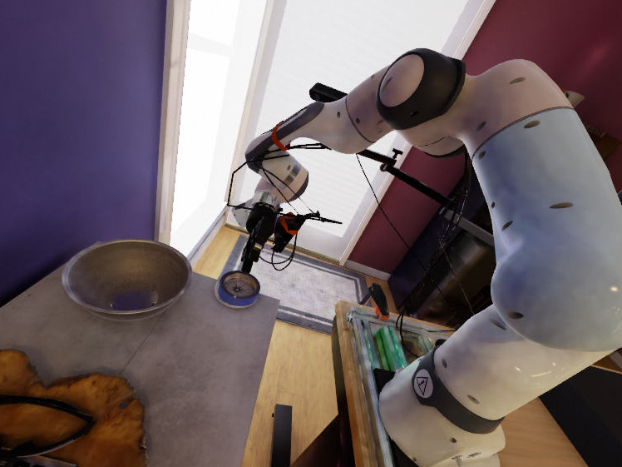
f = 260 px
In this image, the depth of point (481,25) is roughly 149.9 cm.
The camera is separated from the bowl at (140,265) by 55.1 cm.
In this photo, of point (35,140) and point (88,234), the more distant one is point (88,234).
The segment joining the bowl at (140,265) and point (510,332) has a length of 66.7 cm.
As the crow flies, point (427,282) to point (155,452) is 182.8 cm.
